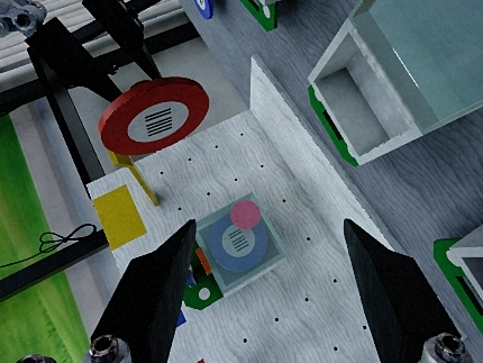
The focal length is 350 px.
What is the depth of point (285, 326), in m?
0.386
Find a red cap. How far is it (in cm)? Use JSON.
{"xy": [147, 115], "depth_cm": 17.9}
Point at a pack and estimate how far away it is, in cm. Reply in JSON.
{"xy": [230, 238], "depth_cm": 36.0}
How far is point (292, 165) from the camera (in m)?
0.460
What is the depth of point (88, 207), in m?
1.061
